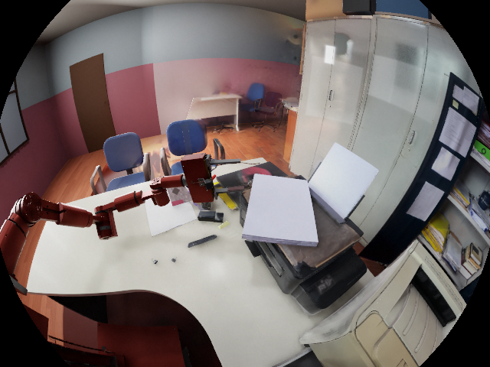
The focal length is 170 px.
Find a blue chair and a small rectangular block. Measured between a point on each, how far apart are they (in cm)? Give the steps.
Blue chair: pixel (119, 160), depth ≈ 139.6 cm
Small rectangular block: pixel (210, 217), depth ≈ 70.1 cm
Offset across the image ≈ 115.6 cm
Depth offset = 139.6 − 70.1 = 69.5 cm
Straight-line distance = √(offset across the image² + depth offset²) = √(115.6² + 69.5²) = 134.9 cm
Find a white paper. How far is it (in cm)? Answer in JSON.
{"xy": [354, 178], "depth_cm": 53.9}
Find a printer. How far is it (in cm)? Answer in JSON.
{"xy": [315, 290], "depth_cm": 39.3}
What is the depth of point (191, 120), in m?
1.585
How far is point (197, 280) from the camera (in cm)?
50.3
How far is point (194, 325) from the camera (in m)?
0.877
